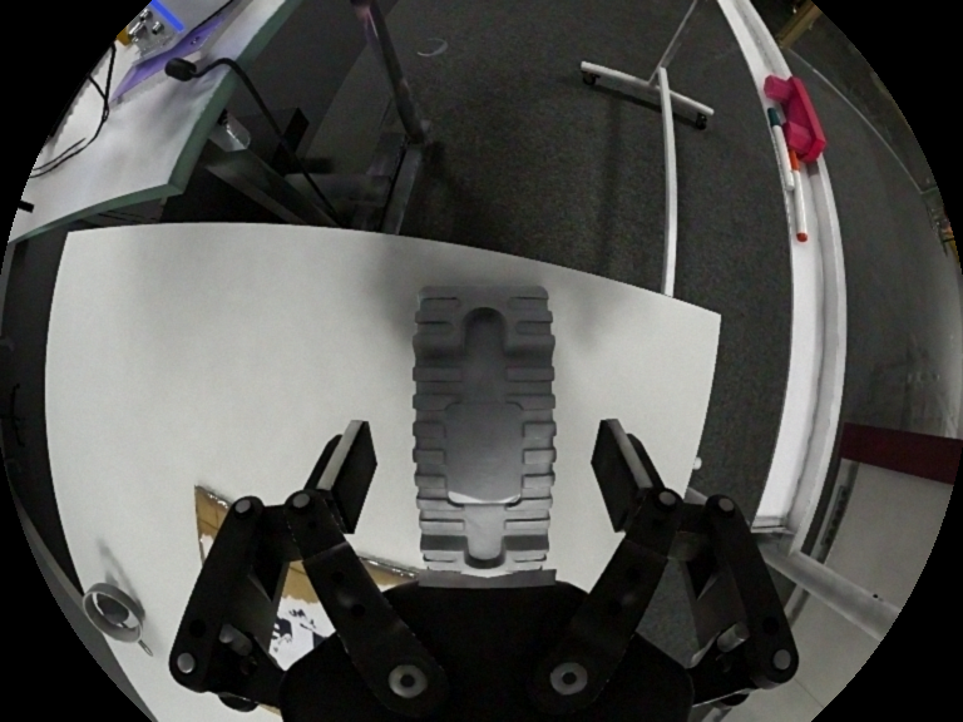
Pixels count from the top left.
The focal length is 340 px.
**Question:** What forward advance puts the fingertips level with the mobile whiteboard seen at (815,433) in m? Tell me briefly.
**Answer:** It's 0.064 metres.

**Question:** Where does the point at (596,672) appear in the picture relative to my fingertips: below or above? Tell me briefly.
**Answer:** In the picture, the point at (596,672) is below the fingertips.

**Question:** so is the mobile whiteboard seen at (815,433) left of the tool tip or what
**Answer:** nope

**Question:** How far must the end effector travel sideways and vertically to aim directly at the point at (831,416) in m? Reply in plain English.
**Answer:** 0.376 metres right and 0.067 metres down to line up with the point at (831,416).

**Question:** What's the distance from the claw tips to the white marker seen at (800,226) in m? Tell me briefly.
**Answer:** 0.411 metres in a straight line.

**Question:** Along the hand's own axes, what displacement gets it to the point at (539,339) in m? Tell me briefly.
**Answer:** About 0.021 metres right, 0.034 metres up and 0.006 metres forward.

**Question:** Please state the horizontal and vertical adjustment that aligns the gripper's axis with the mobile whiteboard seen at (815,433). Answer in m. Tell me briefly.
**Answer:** The gripper should go 0.365 metres right and 0.091 metres down.

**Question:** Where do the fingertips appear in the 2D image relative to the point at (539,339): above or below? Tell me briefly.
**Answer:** The fingertips appear below the point at (539,339) in the 2D image.

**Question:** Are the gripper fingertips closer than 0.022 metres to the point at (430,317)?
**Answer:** nope

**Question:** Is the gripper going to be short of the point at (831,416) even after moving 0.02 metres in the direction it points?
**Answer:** yep

